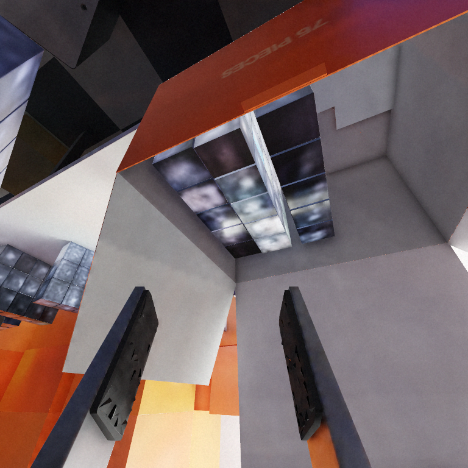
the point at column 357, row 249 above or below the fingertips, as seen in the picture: Above.
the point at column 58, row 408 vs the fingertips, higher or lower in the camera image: Lower.
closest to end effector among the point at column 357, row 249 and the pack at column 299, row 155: The pack at column 299, row 155.
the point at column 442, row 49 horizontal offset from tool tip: 17.9 centimetres to the right.
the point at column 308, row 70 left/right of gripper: Right.
